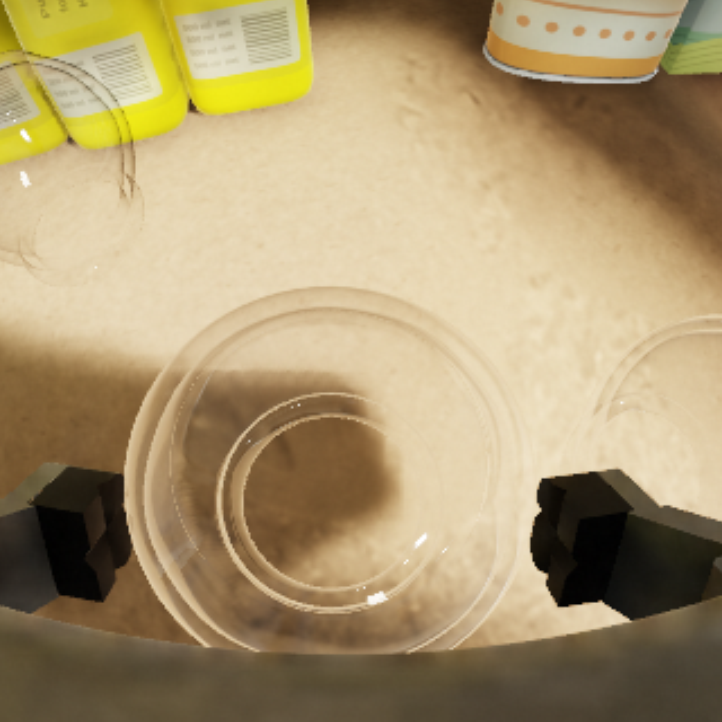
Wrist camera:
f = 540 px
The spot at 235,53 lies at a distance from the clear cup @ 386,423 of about 183 millimeters.
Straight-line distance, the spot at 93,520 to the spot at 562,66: 261 millimeters.
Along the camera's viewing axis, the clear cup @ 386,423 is 68 millimeters out.
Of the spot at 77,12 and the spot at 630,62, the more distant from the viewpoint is the spot at 630,62.
